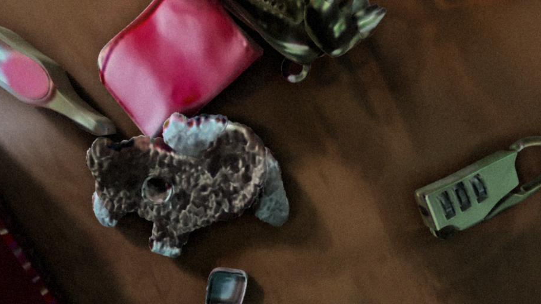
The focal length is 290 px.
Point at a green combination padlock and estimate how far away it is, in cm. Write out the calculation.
Position in the image: (447, 205)
Edge pixels: (477, 161), (502, 213)
Apparent size = sqrt((502 - 477)^2 + (213 - 161)^2) = 58 px
True size ≈ 2.2 cm
Depth = focal length * true size / apparent size = 290 * 2.2 / 58 = 11.0 cm
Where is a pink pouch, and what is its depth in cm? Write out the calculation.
Position in the image: (180, 34)
Edge pixels: (116, 101), (225, 9)
Apparent size = sqrt((225 - 116)^2 + (101 - 9)^2) = 143 px
True size ≈ 5.1 cm
Depth = focal length * true size / apparent size = 290 * 5.1 / 143 = 10.3 cm
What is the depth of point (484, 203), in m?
0.11
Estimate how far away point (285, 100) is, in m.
0.11
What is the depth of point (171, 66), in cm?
9.9
